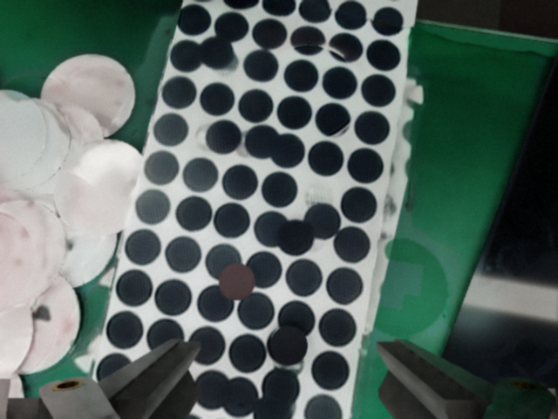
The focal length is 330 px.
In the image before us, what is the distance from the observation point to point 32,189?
16.8cm

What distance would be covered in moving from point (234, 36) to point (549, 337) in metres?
0.216

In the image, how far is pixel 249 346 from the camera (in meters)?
0.156

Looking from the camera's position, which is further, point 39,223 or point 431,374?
point 39,223

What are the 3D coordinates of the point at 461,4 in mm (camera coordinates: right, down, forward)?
(302, -338, 544)

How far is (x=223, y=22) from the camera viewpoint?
0.572 feet

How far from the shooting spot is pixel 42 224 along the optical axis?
0.160m

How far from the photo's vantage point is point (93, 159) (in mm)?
168

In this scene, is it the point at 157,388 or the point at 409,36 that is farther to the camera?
the point at 409,36

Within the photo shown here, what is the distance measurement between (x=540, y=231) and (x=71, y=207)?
0.771 ft

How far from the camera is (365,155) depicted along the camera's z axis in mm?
164

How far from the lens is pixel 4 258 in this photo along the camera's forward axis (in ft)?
0.517

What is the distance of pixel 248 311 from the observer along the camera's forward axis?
15.8 centimetres

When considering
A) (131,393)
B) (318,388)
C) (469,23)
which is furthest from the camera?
(469,23)

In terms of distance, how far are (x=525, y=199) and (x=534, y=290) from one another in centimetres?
4.5

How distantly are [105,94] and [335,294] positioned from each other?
159 mm

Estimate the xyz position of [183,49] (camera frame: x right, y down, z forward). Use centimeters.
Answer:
(-5.0, -8.4, 17.2)
